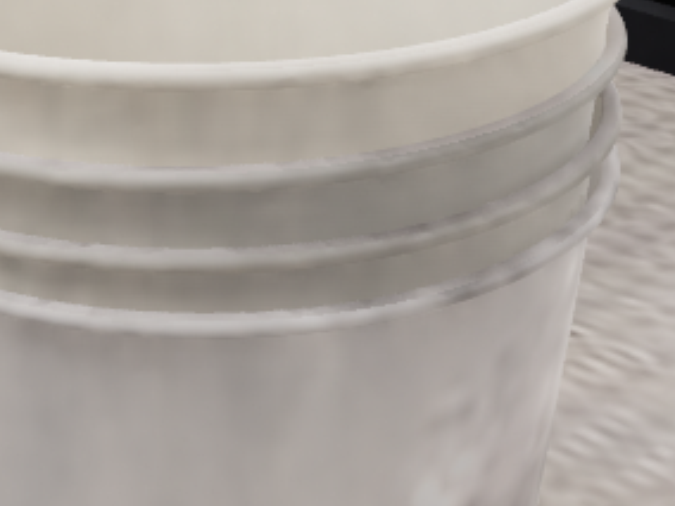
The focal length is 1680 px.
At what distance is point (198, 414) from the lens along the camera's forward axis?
4.99 inches

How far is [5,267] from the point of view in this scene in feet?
0.409

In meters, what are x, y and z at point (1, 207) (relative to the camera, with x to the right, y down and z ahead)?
(-0.025, -0.003, 0.122)

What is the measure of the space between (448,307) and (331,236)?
1.2 cm

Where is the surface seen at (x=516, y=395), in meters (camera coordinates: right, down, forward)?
(0.015, 0.012, 0.141)

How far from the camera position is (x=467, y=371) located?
0.134 metres

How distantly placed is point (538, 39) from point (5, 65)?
0.038 metres

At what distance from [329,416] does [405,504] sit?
1.3 centimetres

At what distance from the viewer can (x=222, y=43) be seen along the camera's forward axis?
0.181 m

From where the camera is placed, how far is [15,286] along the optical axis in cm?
12.5

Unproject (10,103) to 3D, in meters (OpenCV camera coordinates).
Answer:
(-0.023, -0.011, 0.118)

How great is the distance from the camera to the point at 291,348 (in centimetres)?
12.5

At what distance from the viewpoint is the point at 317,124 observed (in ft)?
0.384

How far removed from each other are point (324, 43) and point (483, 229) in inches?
2.33

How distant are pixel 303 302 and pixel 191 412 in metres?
0.012

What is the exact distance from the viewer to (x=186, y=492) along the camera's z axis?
13.1 centimetres

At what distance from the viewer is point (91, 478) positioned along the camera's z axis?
0.132 m
